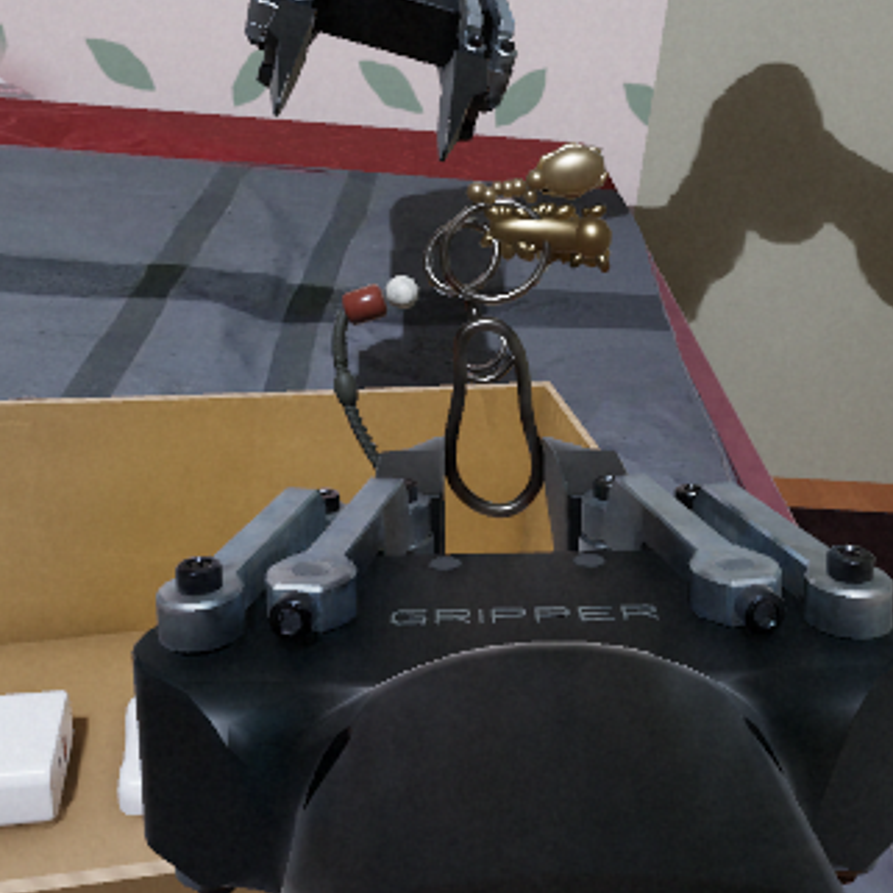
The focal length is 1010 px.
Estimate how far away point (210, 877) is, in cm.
11.0
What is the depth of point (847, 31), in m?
1.213
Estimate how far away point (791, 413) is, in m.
1.425
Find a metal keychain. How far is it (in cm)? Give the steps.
Pixel: (560, 232)
Opposite edges: (517, 178), (517, 514)
Apparent size = 514 - 178 = 336 px
Actual size: about 7.5 cm
Depth = focal length * actual size / apparent size = 1010 * 7.5 / 336 = 22.5 cm
